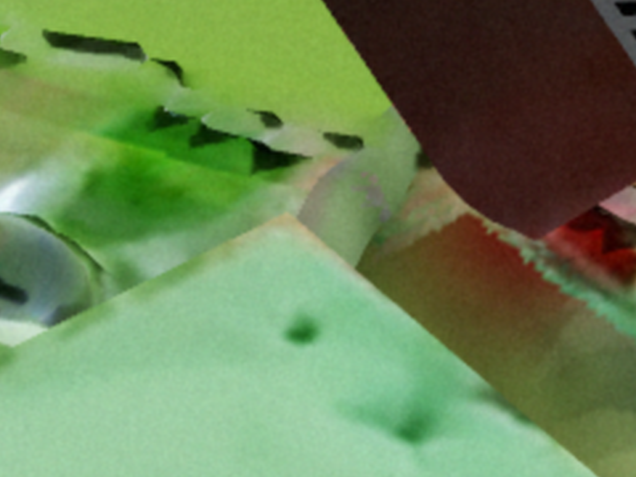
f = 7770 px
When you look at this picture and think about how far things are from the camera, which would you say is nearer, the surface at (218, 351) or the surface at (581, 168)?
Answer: In this photo, of the surface at (218, 351) and the surface at (581, 168), the one closer to the camera is the surface at (581, 168).
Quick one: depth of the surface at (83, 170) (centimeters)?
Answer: Looking through the camera, the surface at (83, 170) is about 89.4 cm away.
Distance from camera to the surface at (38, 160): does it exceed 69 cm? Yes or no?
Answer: yes
